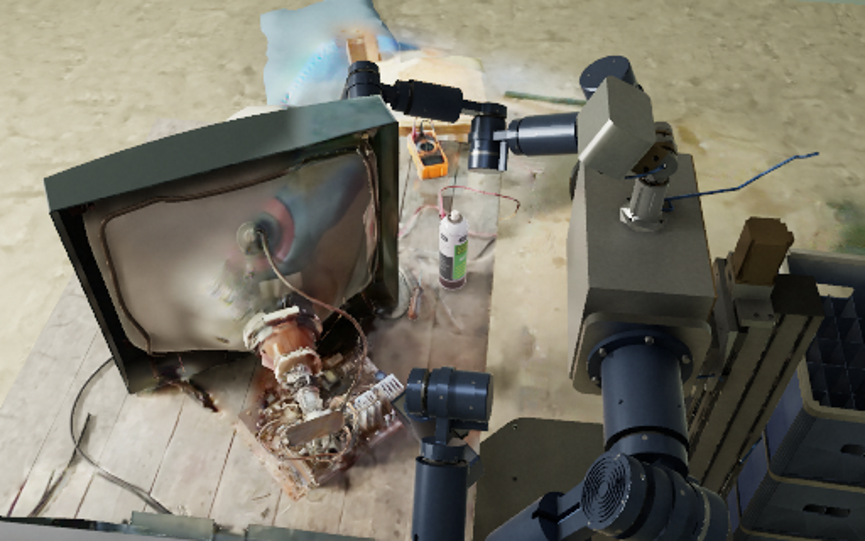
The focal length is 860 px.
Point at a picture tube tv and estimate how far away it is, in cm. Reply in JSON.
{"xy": [164, 311], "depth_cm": 132.2}
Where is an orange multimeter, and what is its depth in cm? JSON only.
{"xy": [428, 159], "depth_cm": 196.2}
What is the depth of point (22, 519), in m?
1.12
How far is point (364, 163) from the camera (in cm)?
136.4
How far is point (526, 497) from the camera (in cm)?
192.2
